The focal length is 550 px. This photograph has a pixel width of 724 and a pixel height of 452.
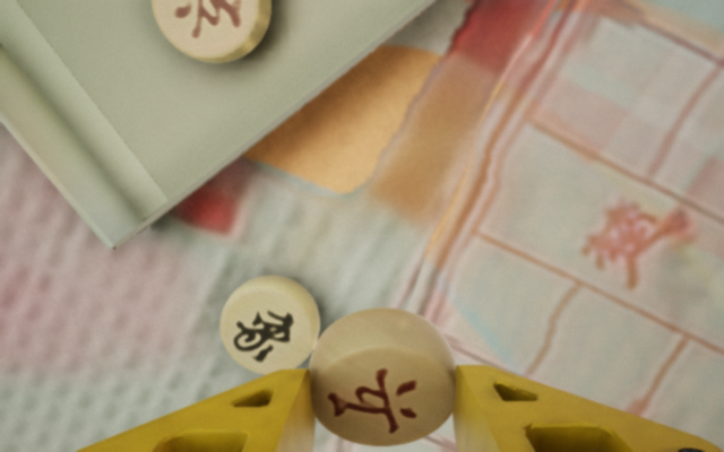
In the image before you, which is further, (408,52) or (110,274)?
(110,274)

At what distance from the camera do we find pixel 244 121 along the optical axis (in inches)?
5.41

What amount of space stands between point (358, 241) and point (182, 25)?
67 millimetres

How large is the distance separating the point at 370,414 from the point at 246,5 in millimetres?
90

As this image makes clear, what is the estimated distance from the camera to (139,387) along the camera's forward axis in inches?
6.53

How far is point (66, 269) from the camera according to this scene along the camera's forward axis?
158 mm

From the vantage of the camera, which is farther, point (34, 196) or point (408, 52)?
point (34, 196)

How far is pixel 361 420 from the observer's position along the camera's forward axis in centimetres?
9.6

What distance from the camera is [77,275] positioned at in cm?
15.8

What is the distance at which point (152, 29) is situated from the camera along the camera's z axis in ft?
0.441

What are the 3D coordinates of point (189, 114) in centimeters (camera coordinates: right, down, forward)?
(-4.4, -2.8, 13.9)

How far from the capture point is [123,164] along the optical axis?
14.4cm

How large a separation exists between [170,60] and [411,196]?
6.9 centimetres

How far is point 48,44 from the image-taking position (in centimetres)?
13.9

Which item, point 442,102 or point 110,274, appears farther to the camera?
point 110,274

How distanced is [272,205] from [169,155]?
1.16 inches

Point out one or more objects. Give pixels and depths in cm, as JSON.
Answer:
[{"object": "black elephant", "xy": [275, 321], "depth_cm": 14.3}]

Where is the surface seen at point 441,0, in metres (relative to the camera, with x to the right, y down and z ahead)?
(0.019, -0.052, 0.127)
